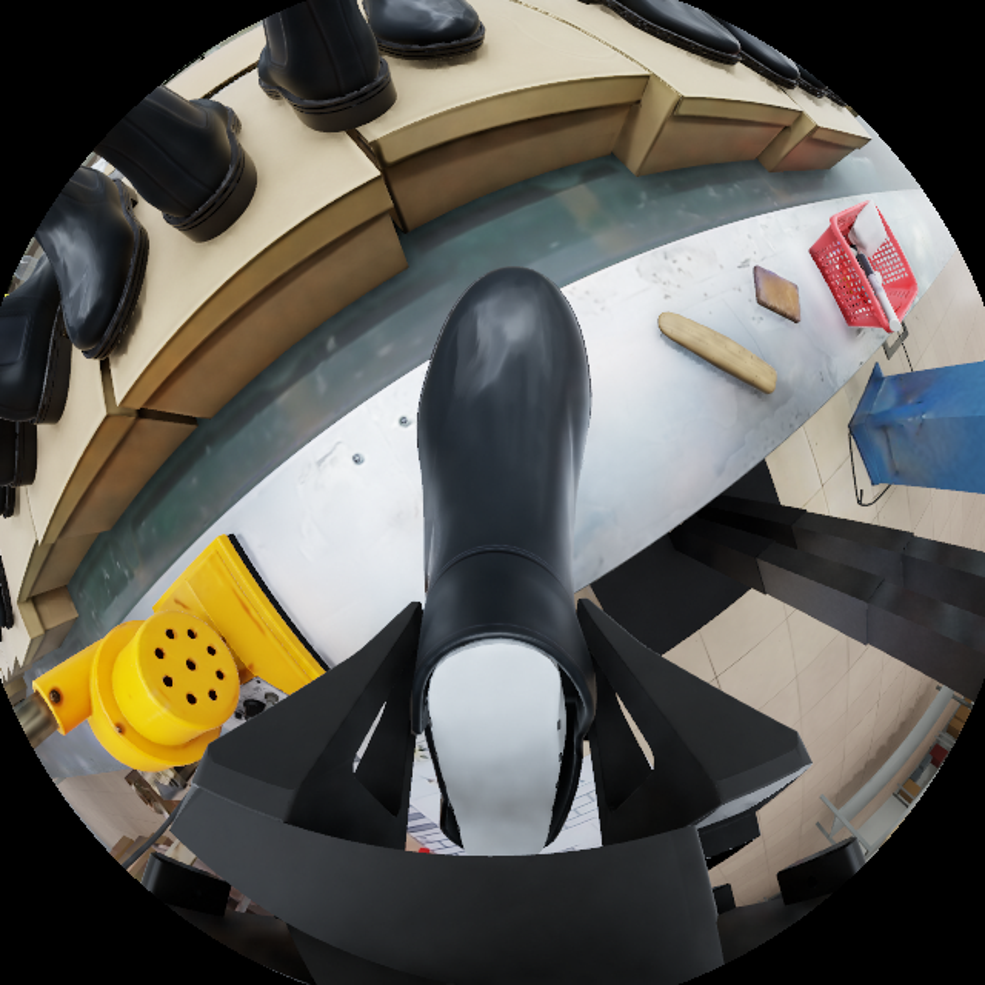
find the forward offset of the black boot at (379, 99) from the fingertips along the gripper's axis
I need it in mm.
Estimated 151 mm.
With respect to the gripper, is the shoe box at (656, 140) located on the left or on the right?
The answer is right.
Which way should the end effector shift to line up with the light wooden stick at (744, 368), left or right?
right
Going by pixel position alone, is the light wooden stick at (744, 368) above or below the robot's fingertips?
In the photo, the light wooden stick at (744, 368) is above the robot's fingertips.
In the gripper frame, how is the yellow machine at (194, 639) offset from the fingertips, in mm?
The TCP reaches the yellow machine at (194, 639) after a tool-frame translation of 216 mm left, 94 mm down and 40 mm forward.
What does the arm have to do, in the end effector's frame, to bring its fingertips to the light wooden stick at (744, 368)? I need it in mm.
The hand-frame displacement from the fingertips to the light wooden stick at (744, 368) is 223 mm right, 68 mm up and 200 mm forward.
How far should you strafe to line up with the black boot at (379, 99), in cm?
7.7 cm left to line up with the black boot at (379, 99).
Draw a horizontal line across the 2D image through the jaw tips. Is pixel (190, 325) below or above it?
Pixel (190, 325) appears above the jaw tips in the 2D image.
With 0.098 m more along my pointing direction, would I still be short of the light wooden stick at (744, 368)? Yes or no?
Yes.
